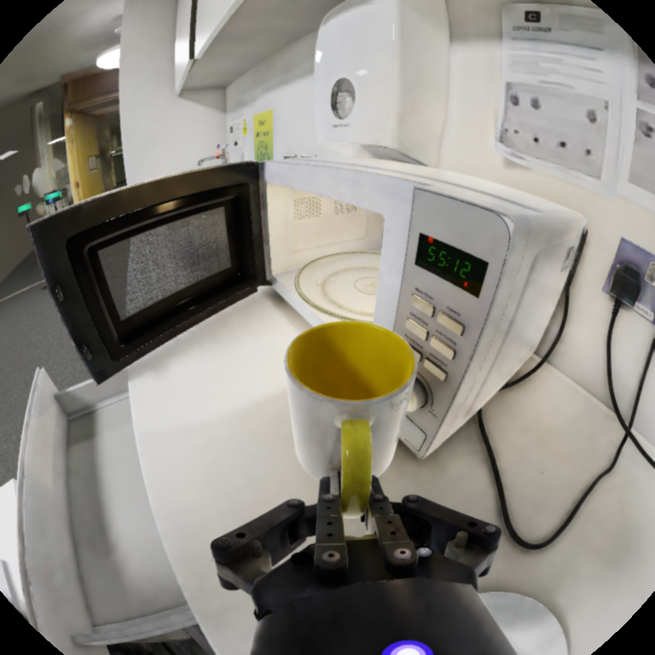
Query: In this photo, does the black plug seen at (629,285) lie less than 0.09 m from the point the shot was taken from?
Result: Nope.
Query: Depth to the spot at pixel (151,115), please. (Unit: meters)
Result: I'd say 0.990 m.
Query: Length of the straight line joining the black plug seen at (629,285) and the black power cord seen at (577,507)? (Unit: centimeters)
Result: approx 28.0 cm
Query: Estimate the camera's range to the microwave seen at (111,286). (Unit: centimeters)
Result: 31.1 cm.
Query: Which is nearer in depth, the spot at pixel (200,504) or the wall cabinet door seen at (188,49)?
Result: Pretty sure it's the spot at pixel (200,504).
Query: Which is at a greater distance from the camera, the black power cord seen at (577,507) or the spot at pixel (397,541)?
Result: Probably the black power cord seen at (577,507).
